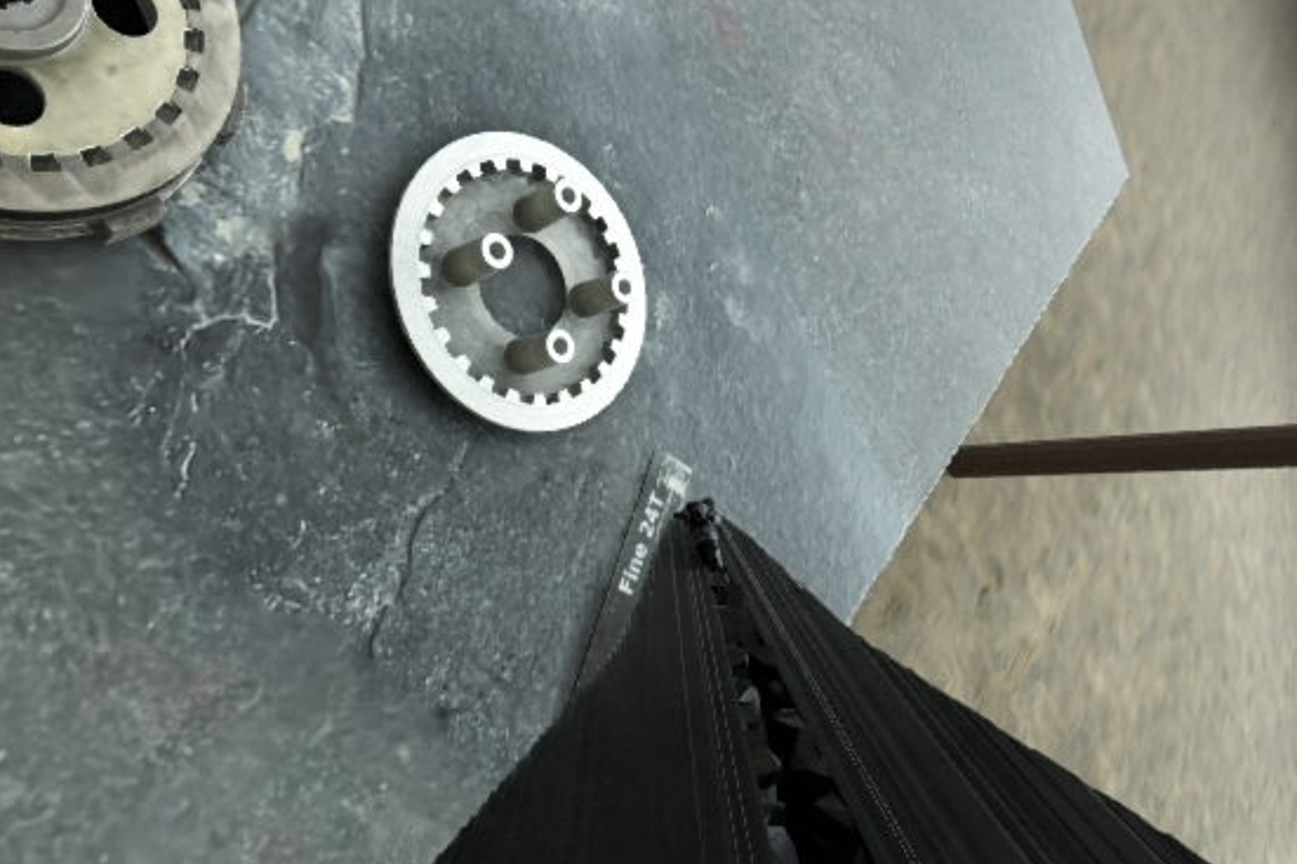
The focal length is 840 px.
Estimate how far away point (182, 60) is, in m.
0.223
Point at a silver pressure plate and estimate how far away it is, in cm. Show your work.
Location: (514, 373)
Edges: (516, 134), (516, 430)
Apparent size = 430 - 134 = 296 px
True size ≈ 10.9 cm
Distance from the camera = focal length × true size / apparent size = 840 × 10.9 / 296 = 30.9 cm
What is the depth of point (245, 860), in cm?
24.5
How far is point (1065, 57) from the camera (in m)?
0.646
